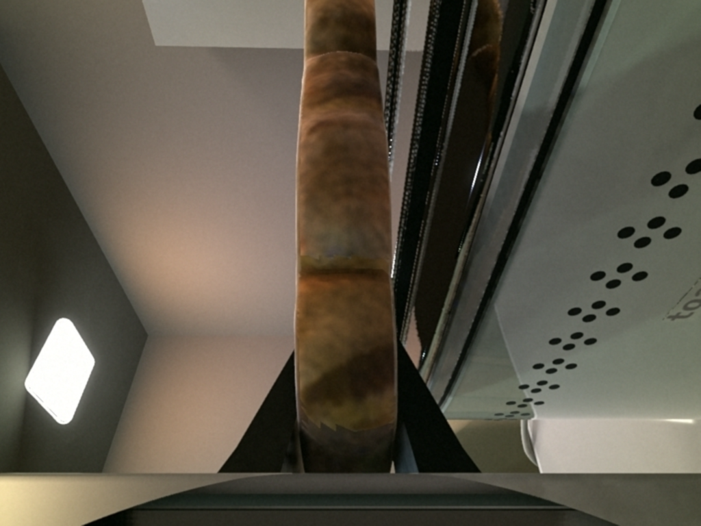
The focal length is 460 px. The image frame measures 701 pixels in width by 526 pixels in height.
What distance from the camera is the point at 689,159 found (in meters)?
0.09

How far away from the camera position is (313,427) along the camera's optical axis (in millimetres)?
89

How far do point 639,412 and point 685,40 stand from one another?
15.9 centimetres

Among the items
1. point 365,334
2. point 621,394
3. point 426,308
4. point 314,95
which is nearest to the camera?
point 365,334

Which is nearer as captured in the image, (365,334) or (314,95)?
(365,334)

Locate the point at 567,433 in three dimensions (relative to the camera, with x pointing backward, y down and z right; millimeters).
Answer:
(-416, 155, 198)

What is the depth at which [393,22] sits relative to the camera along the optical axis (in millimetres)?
219

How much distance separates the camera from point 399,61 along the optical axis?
7.64 inches

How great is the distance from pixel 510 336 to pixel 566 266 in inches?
1.24

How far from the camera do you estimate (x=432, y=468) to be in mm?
84

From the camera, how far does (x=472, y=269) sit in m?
0.11

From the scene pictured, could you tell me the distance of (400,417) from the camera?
96mm

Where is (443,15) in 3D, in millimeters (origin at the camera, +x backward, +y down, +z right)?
(-129, -70, 26)

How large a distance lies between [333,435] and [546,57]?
7.7 cm

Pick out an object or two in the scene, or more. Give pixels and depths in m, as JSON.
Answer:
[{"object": "brown bread slice", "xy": [334, 236], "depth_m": 0.092}]

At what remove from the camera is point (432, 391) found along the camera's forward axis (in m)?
0.16

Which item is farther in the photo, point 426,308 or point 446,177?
point 426,308
